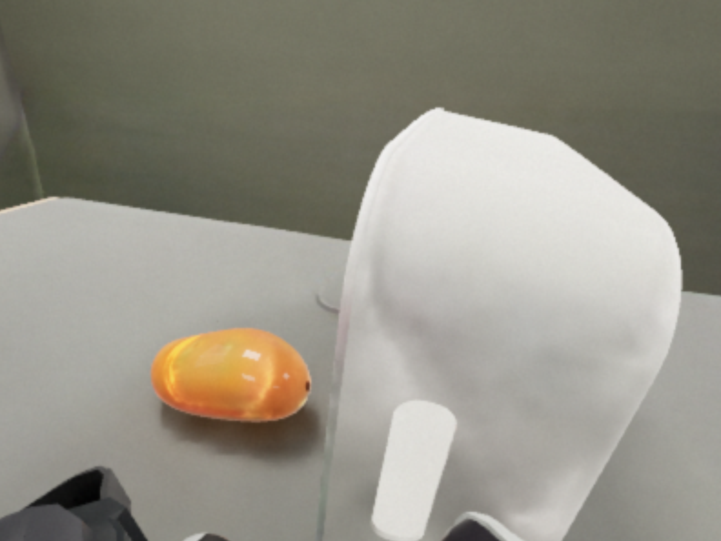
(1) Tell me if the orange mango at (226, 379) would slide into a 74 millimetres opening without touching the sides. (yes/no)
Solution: yes
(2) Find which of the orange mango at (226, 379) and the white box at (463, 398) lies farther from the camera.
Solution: The orange mango is the farther one.
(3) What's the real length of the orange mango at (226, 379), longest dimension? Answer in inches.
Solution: Estimated 4.2 inches.
